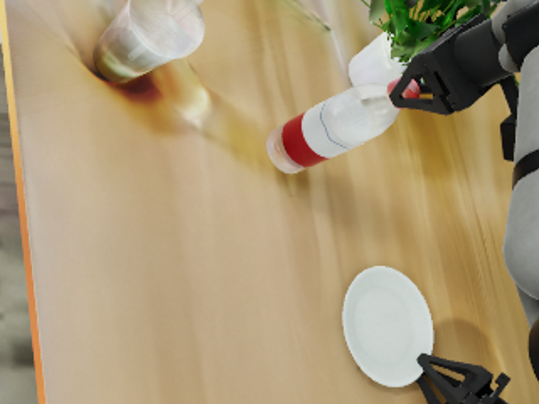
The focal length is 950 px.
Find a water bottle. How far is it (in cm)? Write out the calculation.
Position in the image: (352, 111)
Edges: (320, 103), (343, 151)
Size in the image = √((343 - 320)² + (151 - 103)²) = 53 px
Real size ≈ 6.1 cm
Depth = focal length · real size / size in the image = 950 · 6.1 / 53 = 109.3 cm
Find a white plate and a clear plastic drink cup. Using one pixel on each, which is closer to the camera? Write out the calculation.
White plate: at (381, 339), depth ≈ 121.3 cm
Clear plastic drink cup: at (142, 42), depth ≈ 101.0 cm
Compare the depths: 101.0 < 121.3
Closer: clear plastic drink cup
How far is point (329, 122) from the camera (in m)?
1.060
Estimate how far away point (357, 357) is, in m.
1.171
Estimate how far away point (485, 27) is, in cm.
88.7
